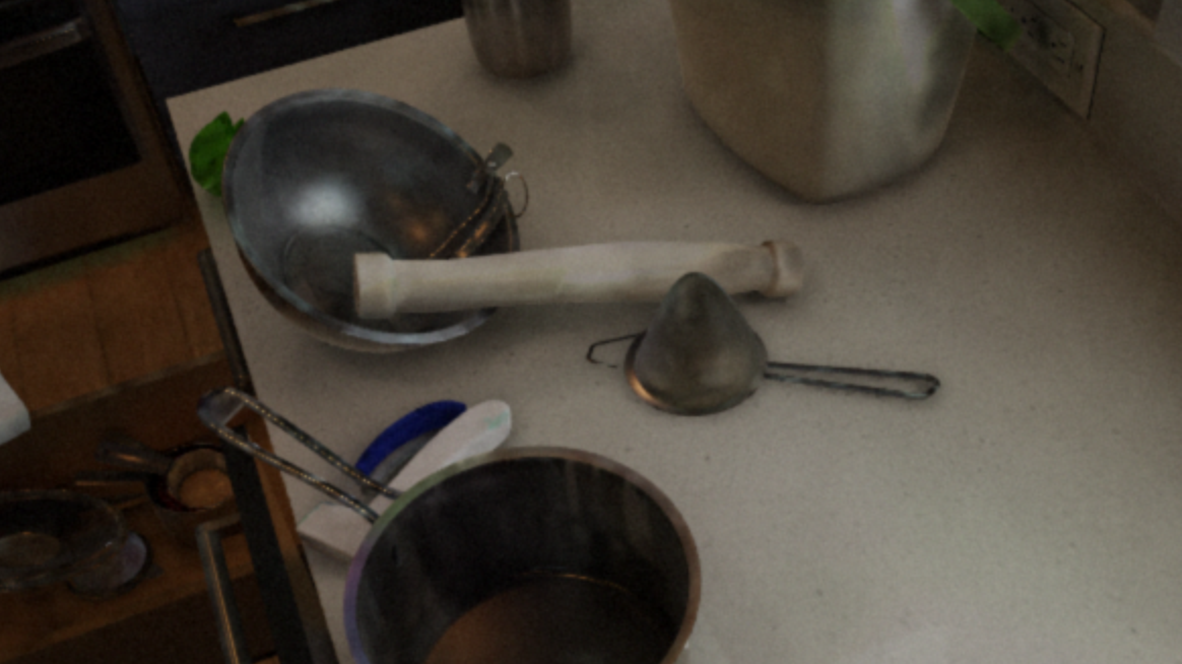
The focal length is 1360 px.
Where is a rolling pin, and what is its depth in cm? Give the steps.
Location: (543, 275)
Opposite edges: (353, 287), (803, 266)
Apparent span = sqrt((803 - 353)^2 + (287 - 266)^2) = 450 px
Physical span: about 28.9 cm
Depth = focal length * physical span / apparent span = 1360 * 28.9 / 450 = 87.3 cm
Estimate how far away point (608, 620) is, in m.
0.75
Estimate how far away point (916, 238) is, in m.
0.95
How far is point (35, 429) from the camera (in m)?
1.22
